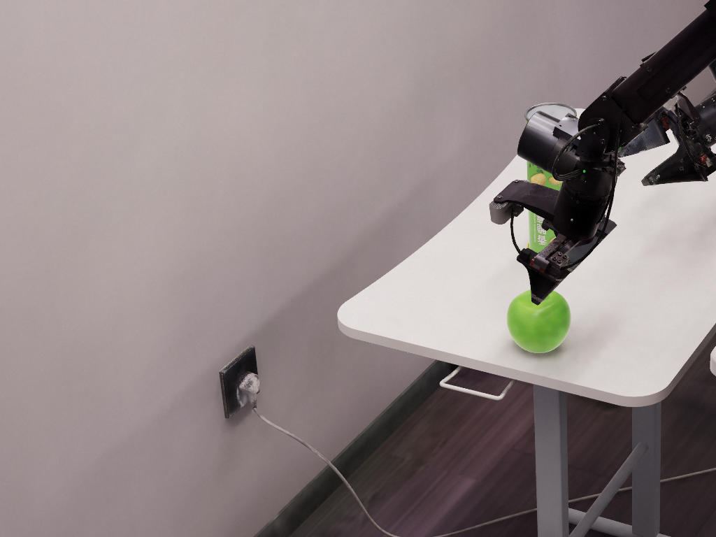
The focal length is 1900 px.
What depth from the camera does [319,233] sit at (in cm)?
305.6

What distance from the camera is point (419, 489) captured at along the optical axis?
10.699 ft

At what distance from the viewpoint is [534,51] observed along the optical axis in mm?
3585

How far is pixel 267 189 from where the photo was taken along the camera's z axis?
114.11 inches

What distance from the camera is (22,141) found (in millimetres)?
2391

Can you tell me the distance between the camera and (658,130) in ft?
8.60

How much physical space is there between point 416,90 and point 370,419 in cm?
58.4

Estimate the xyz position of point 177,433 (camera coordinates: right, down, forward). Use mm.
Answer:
(-269, 246, 2832)

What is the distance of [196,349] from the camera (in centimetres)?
282.6

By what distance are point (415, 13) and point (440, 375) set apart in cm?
72.0

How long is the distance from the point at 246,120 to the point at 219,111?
7.4 cm

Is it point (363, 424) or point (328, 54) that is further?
point (363, 424)

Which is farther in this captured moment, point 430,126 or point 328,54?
point 430,126

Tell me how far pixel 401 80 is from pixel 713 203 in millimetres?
686

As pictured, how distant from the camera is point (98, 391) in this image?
264.0 cm

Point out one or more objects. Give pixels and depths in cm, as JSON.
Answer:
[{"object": "green apple", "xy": [551, 327], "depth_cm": 234.5}]

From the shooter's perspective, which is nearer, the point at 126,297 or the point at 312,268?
the point at 126,297

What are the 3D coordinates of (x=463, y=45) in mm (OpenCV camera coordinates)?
(185, -392, 3337)
